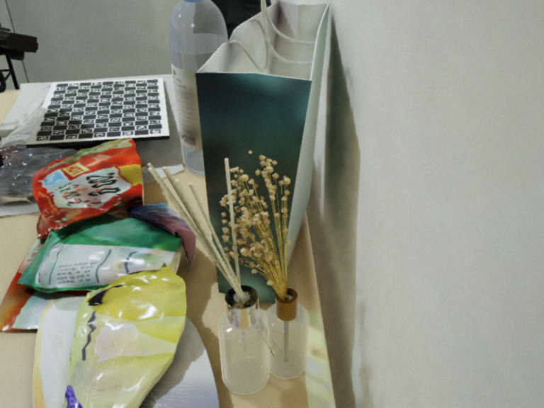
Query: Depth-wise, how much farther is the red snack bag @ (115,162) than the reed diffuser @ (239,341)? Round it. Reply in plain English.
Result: It's 27 cm deeper.
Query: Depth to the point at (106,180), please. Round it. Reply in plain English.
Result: Roughly 76 cm from the viewpoint.
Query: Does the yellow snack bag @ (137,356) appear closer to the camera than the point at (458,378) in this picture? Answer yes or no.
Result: No.
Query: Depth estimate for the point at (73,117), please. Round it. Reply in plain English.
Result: Its depth is about 95 cm.
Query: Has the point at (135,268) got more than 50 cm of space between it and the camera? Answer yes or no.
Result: Yes.
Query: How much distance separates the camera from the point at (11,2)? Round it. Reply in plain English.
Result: It's about 242 cm away.
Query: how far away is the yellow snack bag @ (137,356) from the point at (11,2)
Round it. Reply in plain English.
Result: The distance is about 230 cm.
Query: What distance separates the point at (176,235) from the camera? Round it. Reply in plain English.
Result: 68 cm, roughly.
